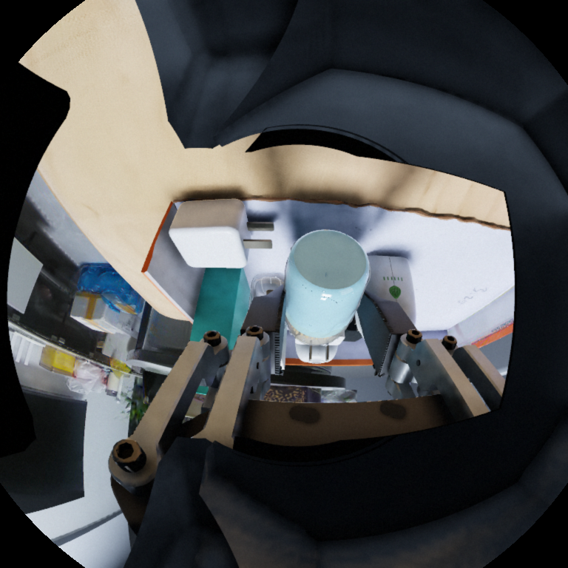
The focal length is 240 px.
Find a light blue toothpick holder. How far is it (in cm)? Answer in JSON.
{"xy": [335, 299], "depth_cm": 9.4}
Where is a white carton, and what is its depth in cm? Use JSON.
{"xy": [83, 305], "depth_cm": 77.5}
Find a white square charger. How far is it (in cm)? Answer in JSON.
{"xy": [194, 237], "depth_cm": 10.9}
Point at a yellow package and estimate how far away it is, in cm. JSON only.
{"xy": [55, 355], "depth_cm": 76.5}
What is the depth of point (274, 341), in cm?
8.0
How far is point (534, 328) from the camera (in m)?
0.01
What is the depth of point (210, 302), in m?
0.16
